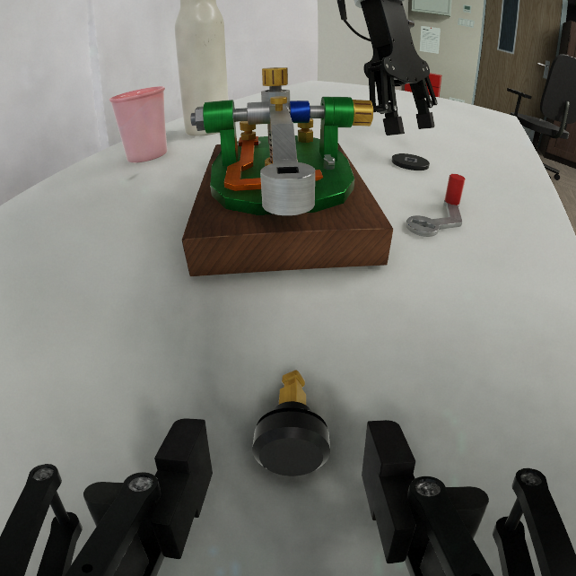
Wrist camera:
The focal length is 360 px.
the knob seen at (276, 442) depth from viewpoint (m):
0.10
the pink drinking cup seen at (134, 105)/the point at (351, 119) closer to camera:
point at (351, 119)
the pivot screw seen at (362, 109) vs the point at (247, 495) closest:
point at (247, 495)
